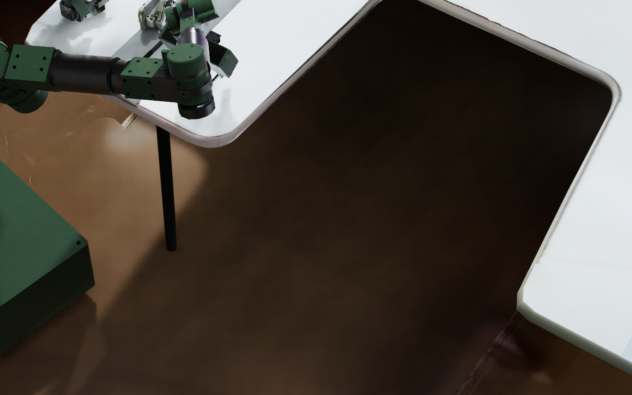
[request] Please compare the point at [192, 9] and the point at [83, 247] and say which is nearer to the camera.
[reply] the point at [192, 9]
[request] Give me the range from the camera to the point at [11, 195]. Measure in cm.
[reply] 288 cm
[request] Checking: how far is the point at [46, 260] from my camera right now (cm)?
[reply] 276 cm
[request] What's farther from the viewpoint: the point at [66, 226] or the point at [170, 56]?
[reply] the point at [66, 226]
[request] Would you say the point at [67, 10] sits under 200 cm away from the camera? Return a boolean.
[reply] false
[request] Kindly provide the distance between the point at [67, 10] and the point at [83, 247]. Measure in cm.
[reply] 63 cm
